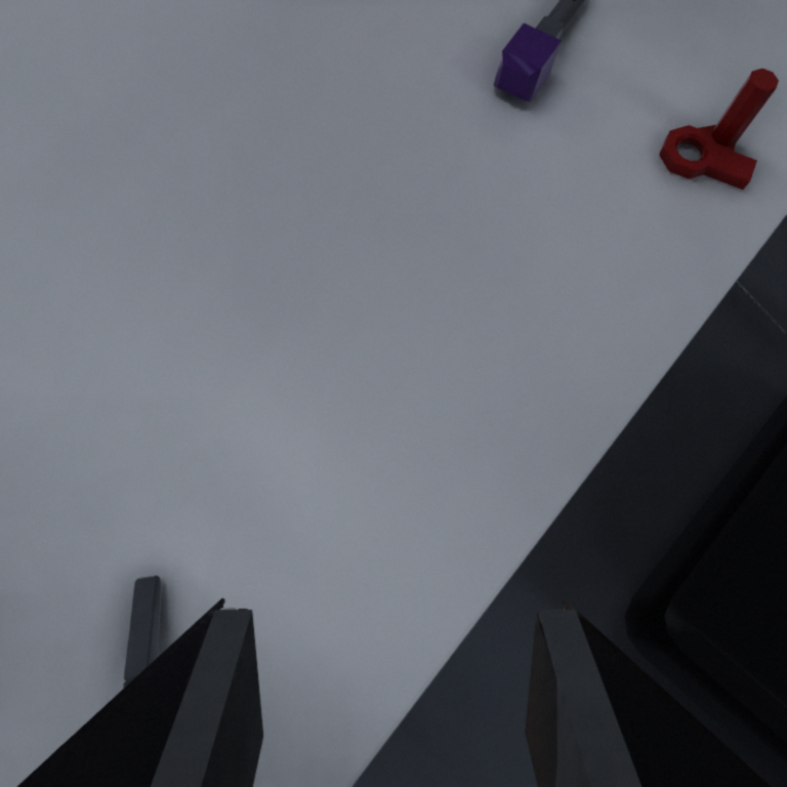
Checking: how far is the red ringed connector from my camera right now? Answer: The camera is 241 mm from the red ringed connector.
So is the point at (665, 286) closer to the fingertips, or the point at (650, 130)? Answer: That would be the point at (665, 286).
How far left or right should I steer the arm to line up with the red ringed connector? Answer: Close to 111 mm to the right.
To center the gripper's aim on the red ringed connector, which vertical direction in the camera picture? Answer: Up, toward the red ringed connector.
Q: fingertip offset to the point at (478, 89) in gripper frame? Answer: You'd move 30 mm to the right, 98 mm up and 182 mm forward.
